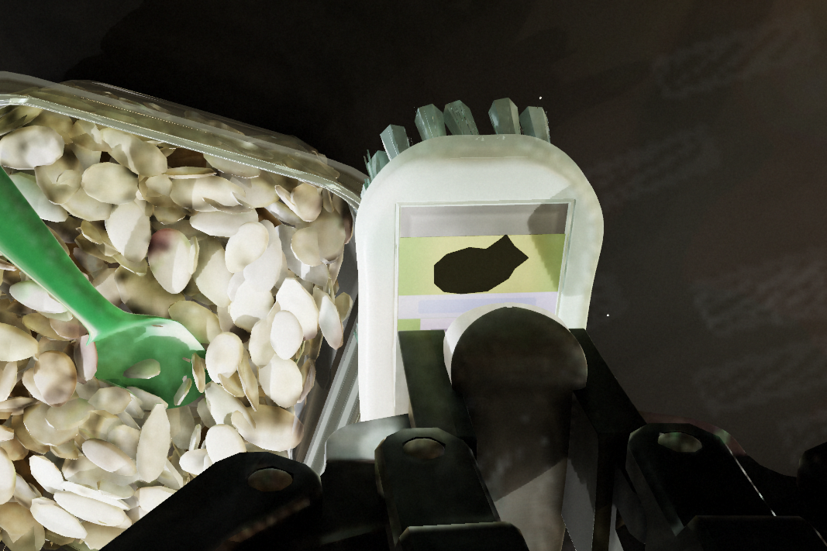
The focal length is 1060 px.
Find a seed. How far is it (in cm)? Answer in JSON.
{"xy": [120, 465], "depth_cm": 33.7}
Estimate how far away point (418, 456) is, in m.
0.123
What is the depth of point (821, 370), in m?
0.379
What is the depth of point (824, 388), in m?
0.383
